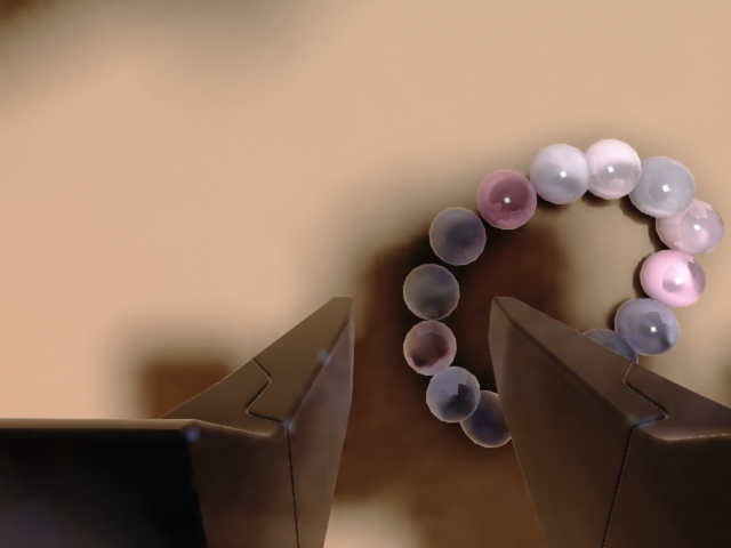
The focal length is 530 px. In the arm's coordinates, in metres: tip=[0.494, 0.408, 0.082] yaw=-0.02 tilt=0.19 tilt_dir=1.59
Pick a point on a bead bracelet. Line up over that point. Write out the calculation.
Bead bracelet: pixel (562, 162)
Going straight down, the gripper lands at: (417, 302)
Gap right in the image ≈ 0.031 m
Gap up in the image ≈ 0.032 m
Image right, in the arm's axes = (cos(yaw), sin(yaw)) = (cos(-0.02), sin(-0.02)) = (1.000, -0.020)
Image up, in the arm's axes = (-sin(yaw), cos(yaw)) = (0.020, 1.000)
Move = gap right × image right + gap up × image up = 0.031 × (1.000, -0.020) + 0.032 × (0.020, 1.000) = (0.032, 0.031) m
Target = tip + move = (0.494, 0.408) + (0.032, 0.031) = (0.526, 0.439) m
Length of the move = √(0.032² + 0.031²) = 0.045 m
Lined up to begin with (within 0.02 m)? 0.045 ≥ 0.02, so no
